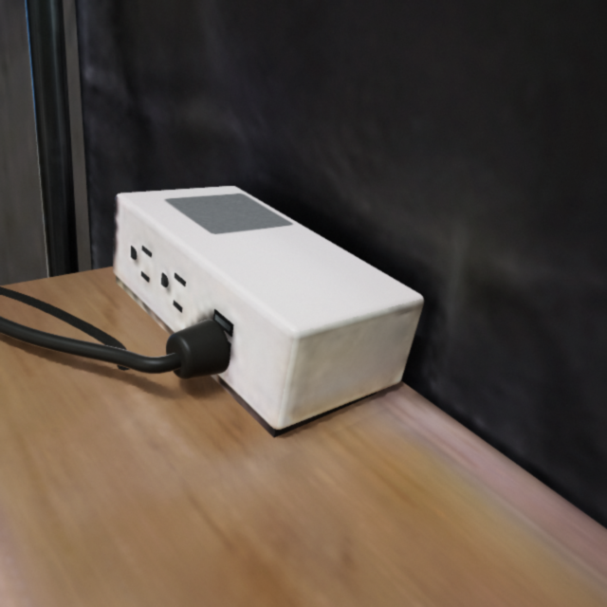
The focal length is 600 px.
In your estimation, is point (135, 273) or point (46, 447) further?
point (135, 273)

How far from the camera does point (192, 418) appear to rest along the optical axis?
0.226m

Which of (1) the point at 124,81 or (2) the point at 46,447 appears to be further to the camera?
(1) the point at 124,81

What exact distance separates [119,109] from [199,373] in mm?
224

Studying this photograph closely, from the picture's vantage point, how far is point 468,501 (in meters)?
0.209

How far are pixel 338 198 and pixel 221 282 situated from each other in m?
0.087

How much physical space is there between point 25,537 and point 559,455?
17.6 centimetres

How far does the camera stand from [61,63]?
383mm

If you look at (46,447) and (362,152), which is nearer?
(46,447)

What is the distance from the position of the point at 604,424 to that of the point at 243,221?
0.561 ft

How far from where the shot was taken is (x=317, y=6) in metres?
0.247

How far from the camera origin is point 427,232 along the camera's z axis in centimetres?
24.9

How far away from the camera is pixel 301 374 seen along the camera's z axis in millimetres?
211

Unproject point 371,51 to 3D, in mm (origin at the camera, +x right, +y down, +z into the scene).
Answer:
(26, -97, 233)

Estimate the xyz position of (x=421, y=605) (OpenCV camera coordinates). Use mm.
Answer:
(33, 86, 171)

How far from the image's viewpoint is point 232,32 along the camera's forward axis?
0.293 metres

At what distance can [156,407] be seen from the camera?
0.750 ft
